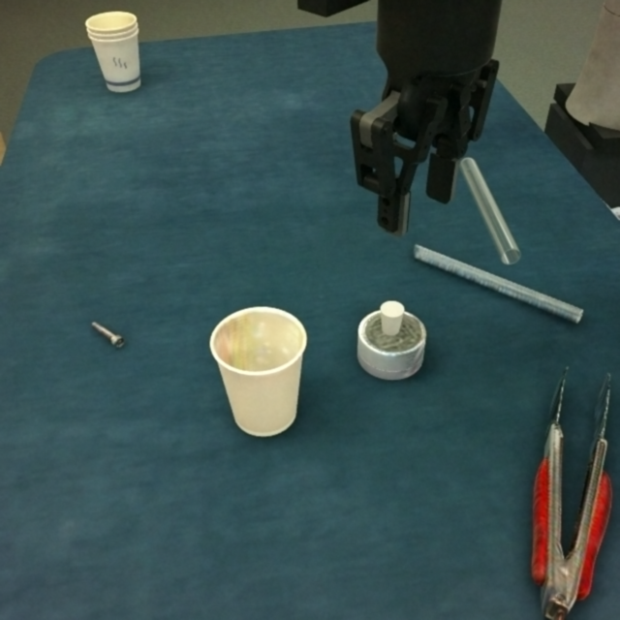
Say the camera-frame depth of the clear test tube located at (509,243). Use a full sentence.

The range from the camera to the clear test tube located at (509,243) is 73.8 centimetres.

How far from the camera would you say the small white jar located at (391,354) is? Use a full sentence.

The distance from the camera to the small white jar located at (391,354) is 60.1 centimetres.

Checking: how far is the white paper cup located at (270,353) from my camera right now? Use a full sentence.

Measured from the camera, the white paper cup located at (270,353) is 59.3 centimetres away.

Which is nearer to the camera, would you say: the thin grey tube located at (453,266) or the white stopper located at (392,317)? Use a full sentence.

Of the two, the thin grey tube located at (453,266) and the white stopper located at (392,317), the one nearest the camera is the white stopper.

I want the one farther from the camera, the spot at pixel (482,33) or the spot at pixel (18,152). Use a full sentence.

Of the spot at pixel (482,33) and the spot at pixel (18,152), the more distant from the viewpoint is the spot at pixel (18,152).

